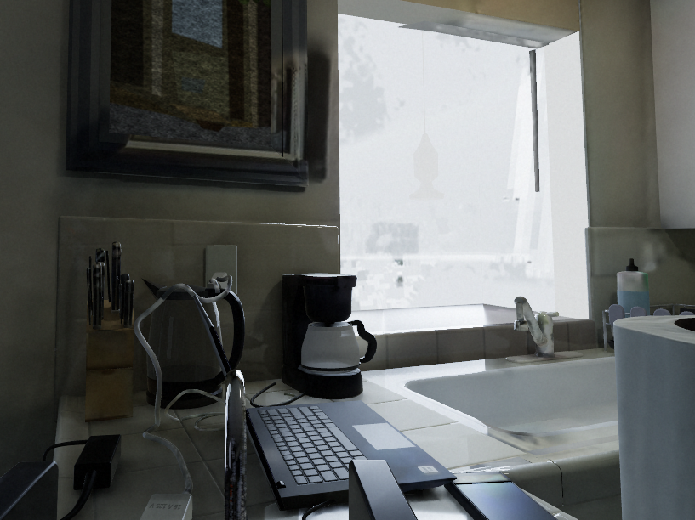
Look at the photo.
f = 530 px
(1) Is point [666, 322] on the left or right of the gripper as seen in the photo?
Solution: right
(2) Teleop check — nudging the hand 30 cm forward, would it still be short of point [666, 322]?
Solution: no
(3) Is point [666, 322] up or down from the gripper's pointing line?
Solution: up
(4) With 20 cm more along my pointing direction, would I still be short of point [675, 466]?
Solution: no
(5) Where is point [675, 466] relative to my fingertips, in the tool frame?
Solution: right 16.6 cm / down 3.4 cm / forward 10.1 cm
